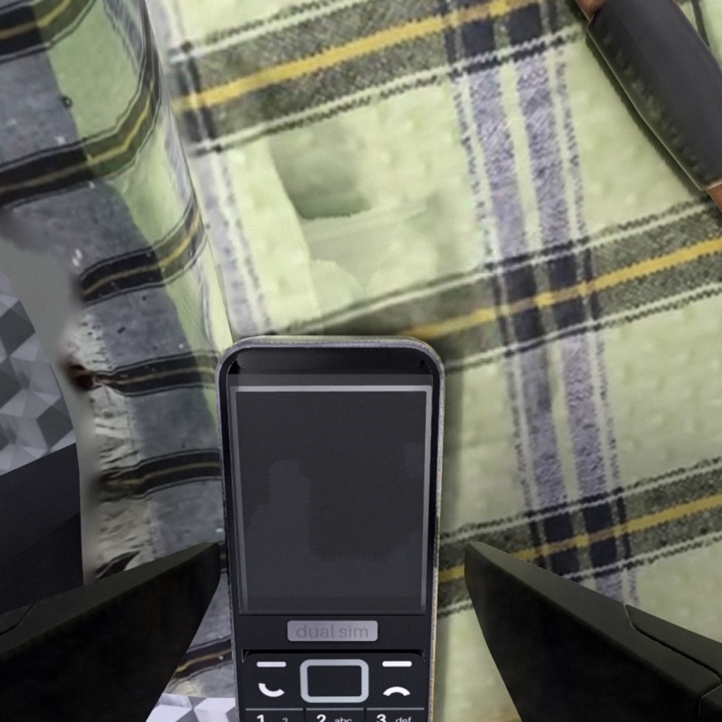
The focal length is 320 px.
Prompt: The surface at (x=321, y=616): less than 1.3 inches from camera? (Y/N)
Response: N

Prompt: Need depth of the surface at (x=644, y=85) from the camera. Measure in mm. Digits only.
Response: 70

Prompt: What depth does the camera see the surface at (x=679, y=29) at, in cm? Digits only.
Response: 6.5

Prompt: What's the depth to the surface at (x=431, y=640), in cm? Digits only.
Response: 7.9

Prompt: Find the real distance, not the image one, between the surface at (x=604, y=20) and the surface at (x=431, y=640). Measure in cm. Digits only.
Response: 14.7

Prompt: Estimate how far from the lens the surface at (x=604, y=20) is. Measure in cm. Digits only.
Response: 6.8

